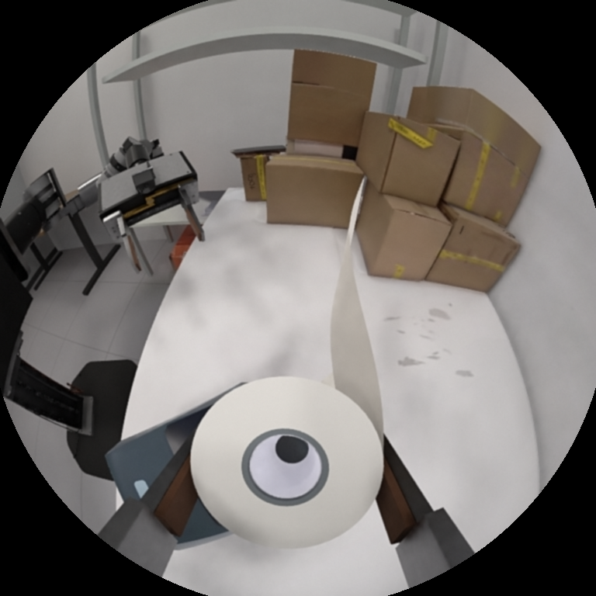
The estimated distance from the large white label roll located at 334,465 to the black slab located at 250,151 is 70.9cm.
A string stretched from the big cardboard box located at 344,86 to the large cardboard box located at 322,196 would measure 35.4cm.
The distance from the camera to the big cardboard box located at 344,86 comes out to 37.7cm.
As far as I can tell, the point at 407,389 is 32.5cm from the camera.
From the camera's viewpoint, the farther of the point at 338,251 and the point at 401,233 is the point at 338,251.
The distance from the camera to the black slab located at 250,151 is 53.4cm.
